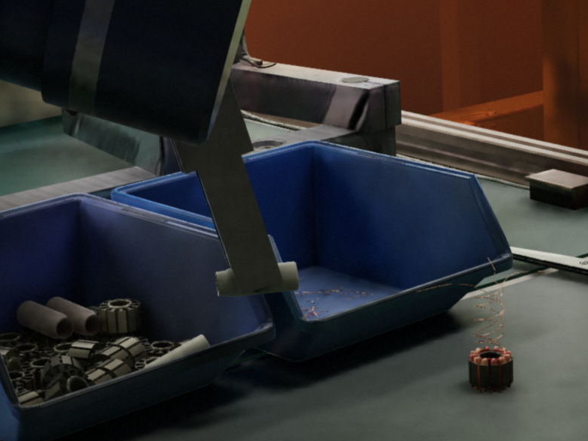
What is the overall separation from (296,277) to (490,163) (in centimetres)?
36.8

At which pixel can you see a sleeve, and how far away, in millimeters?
[32, 311], 749 millimeters

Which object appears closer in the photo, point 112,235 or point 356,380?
point 356,380

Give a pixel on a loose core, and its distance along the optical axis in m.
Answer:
[127,317], 0.744 m

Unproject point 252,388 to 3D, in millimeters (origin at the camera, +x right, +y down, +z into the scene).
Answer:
(-17, 68, 713)

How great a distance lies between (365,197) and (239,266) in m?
0.180

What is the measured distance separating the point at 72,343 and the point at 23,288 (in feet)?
0.152

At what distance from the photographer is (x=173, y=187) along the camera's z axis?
0.808 metres

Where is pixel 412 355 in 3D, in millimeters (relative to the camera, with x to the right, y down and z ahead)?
(49, 56, 738)

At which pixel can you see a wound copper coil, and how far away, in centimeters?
[481, 373], 69.2 centimeters

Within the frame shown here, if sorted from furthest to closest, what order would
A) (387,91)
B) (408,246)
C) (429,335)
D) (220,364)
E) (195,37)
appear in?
(387,91), (408,246), (429,335), (220,364), (195,37)

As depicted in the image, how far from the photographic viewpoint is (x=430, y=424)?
66.6 centimetres

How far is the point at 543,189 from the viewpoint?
95.0cm

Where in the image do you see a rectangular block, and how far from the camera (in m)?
[572, 190], 0.928 m

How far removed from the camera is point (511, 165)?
100.3cm

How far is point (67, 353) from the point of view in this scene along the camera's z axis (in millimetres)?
717

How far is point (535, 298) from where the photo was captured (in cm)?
79.9

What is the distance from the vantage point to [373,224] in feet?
2.712

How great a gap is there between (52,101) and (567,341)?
1.181 ft

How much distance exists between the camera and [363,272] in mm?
834

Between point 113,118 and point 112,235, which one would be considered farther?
point 112,235
